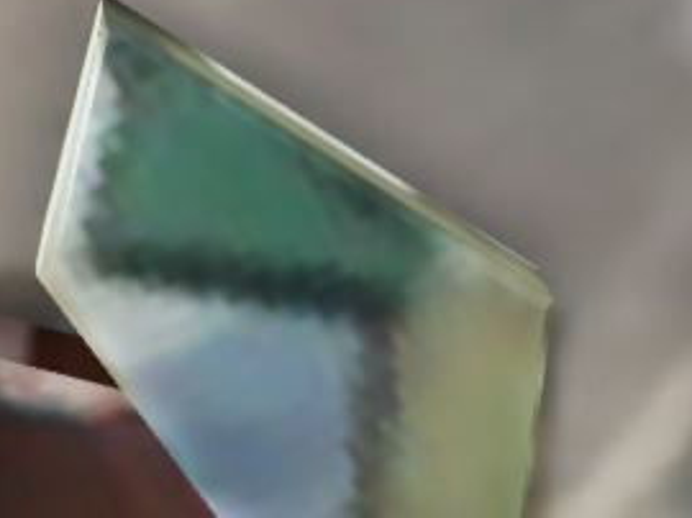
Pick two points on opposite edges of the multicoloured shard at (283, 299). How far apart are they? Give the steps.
Real size ~ 1.7 cm
Edges: (179, 463), (371, 162)
Apparent size = sqrt((371 - 179)**2 + (463 - 162)**2) = 357 px
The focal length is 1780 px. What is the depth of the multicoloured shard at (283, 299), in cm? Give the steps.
Depth = focal length * real size / apparent size = 1780 * 1.7 / 357 = 8.5 cm
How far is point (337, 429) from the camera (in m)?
0.085
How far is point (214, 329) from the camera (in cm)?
8.3
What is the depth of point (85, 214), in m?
0.080
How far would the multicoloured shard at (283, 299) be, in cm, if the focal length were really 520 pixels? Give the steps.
Depth = focal length * real size / apparent size = 520 * 1.7 / 357 = 2.5 cm
